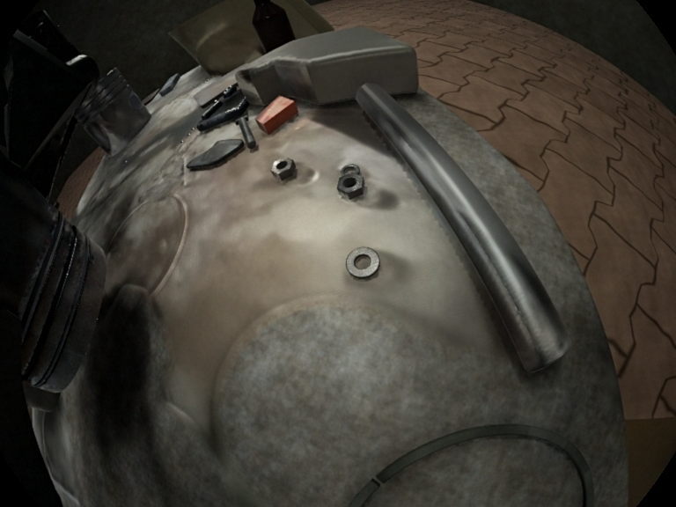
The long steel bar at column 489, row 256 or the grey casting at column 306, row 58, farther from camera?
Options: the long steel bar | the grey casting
the grey casting
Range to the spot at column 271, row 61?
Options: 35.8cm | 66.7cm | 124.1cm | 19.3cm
19.3cm
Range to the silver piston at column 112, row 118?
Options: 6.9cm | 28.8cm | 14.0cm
28.8cm
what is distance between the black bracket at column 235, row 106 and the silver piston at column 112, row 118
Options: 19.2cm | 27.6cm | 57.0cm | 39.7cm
27.6cm
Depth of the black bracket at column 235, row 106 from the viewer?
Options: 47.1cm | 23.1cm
23.1cm
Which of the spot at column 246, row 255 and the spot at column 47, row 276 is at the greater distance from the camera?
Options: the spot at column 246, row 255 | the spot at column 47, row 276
the spot at column 246, row 255
